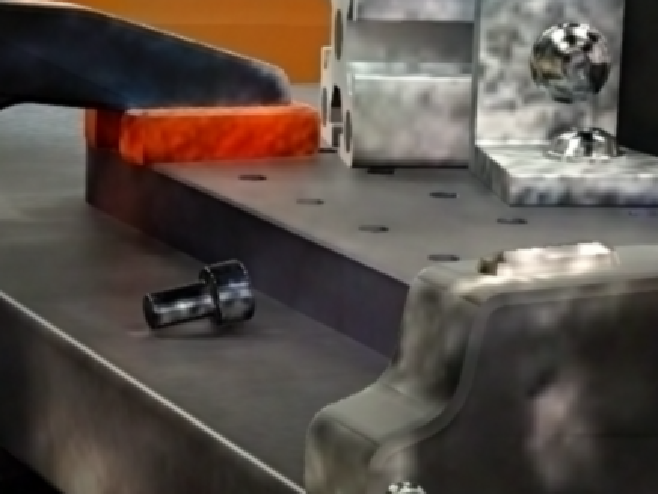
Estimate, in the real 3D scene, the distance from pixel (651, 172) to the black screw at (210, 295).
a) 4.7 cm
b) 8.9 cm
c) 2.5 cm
b

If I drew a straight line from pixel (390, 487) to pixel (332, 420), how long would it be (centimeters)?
1.0 cm

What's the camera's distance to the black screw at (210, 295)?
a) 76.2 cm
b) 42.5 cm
b

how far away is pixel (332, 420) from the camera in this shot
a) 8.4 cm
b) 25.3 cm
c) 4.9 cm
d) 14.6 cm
b

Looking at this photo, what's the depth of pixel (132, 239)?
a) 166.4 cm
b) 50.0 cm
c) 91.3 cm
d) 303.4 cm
b

